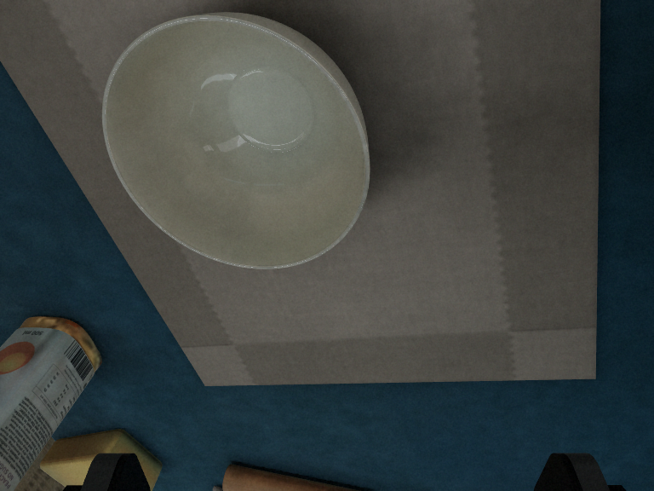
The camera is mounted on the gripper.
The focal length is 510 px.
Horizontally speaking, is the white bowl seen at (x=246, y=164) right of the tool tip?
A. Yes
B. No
B
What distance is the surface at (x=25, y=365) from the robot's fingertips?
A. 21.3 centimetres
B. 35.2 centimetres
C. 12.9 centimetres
B
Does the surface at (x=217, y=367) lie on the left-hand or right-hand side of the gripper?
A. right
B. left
B
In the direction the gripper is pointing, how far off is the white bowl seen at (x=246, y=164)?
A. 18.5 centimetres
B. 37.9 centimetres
A
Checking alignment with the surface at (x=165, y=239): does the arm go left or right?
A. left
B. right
A
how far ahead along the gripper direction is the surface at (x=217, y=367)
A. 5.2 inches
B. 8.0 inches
B
